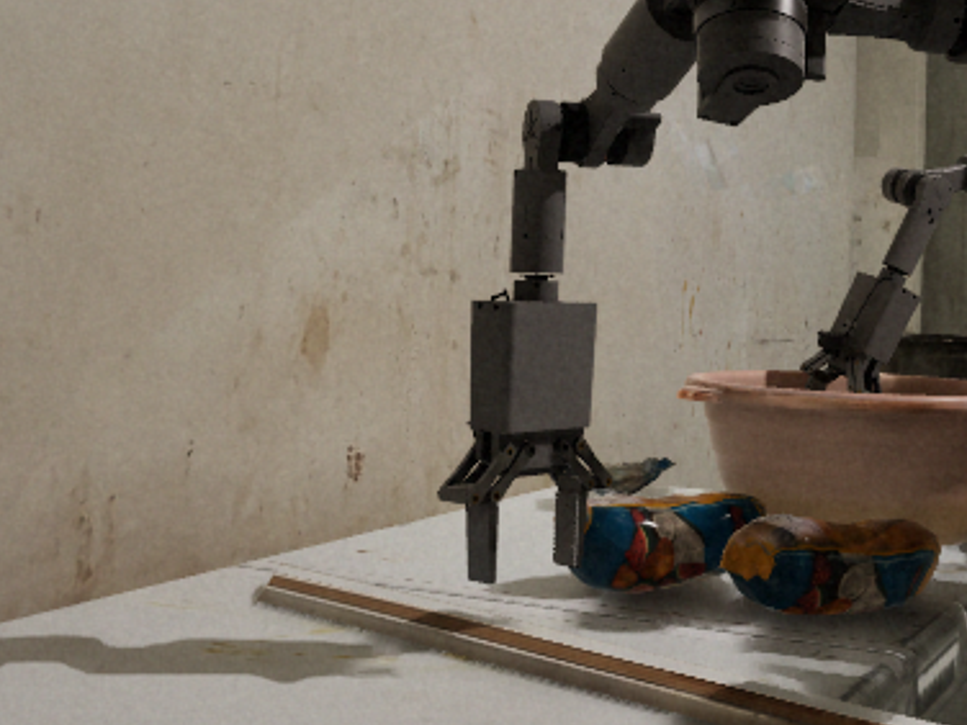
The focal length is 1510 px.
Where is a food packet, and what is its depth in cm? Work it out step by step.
Location: (770, 569)
Opposite edges: (830, 522), (830, 614)
Apparent size = 614 - 522 = 92 px
Physical size ≈ 7.6 cm
Distance from the camera = focal length × physical size / apparent size = 1510 × 7.6 / 92 = 124.7 cm
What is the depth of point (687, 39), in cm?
97.2
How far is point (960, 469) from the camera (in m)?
1.606
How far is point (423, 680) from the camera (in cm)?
103.6
